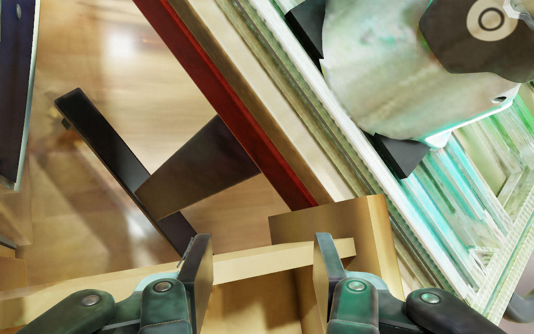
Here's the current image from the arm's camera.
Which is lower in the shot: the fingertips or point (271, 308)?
point (271, 308)
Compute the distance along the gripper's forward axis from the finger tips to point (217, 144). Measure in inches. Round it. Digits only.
12
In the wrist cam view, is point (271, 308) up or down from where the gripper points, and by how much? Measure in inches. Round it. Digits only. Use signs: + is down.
5
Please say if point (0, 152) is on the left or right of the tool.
left
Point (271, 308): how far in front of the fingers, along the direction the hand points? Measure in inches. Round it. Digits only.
5
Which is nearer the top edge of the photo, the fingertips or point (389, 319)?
the fingertips
